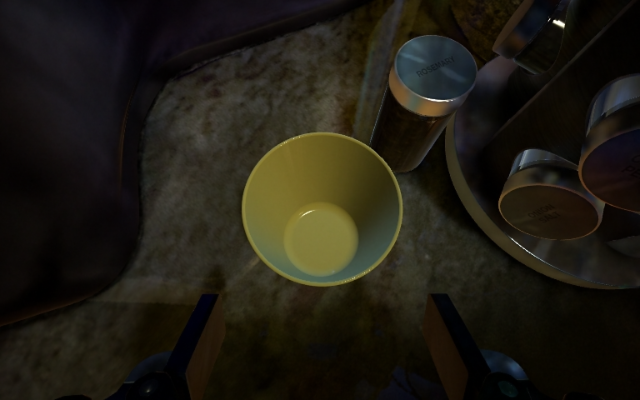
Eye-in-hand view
(1) The yellow plastic cup @ (301, 208): less than 10 cm from camera? Write 1 for yes and 0 for no.
Solution: 0
(2) Which lies at the greater depth: the spice jar @ (407, 137) or the spot at (162, 15)? Tell me briefly.
Solution: The spot at (162, 15), I'd say.
(3) Find the depth of the spot at (597, 253). Tell me briefly.
Solution: Roughly 20.2 cm.
